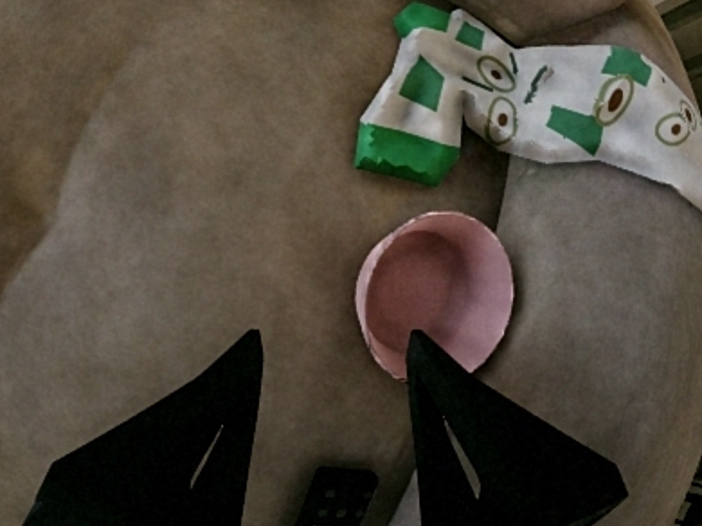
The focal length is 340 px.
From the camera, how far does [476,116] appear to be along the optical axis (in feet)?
0.701

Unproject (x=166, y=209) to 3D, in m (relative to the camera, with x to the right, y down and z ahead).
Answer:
(-0.089, -0.025, 0.146)

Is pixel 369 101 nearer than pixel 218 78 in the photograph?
No

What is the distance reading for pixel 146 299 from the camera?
0.140 meters

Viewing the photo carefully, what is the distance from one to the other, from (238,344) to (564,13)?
35.0 centimetres

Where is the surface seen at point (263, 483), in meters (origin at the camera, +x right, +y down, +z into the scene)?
(-0.044, 0.124, 0.157)

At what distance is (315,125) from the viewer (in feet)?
0.596

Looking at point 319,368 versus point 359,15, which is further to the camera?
point 359,15

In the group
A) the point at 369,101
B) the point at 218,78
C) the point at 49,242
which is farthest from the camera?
the point at 369,101

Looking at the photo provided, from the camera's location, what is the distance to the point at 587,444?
4.73 inches

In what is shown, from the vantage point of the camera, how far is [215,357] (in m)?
0.153

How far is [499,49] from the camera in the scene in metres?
0.223

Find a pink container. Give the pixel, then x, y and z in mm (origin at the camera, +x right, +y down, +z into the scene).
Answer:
(458, 280), at (64, 11, 195)

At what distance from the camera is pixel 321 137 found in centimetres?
18.3

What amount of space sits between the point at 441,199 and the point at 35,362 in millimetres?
258

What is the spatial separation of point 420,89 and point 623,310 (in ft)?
0.569

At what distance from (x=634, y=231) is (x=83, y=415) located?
0.302 meters

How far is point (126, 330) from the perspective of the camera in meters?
0.134
